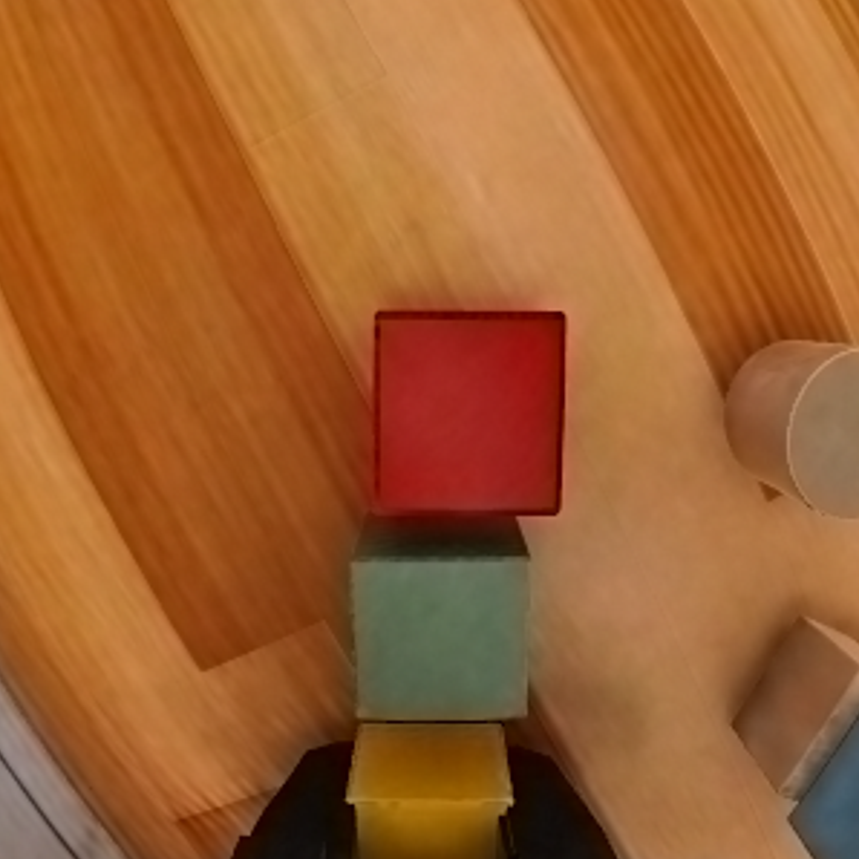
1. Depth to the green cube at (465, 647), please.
About 11.7 centimeters.
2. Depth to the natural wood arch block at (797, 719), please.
About 12.7 centimeters.
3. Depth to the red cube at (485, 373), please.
About 11.4 centimeters.
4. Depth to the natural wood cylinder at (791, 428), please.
About 11.3 centimeters.
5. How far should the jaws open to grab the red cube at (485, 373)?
About 2.9 centimeters.
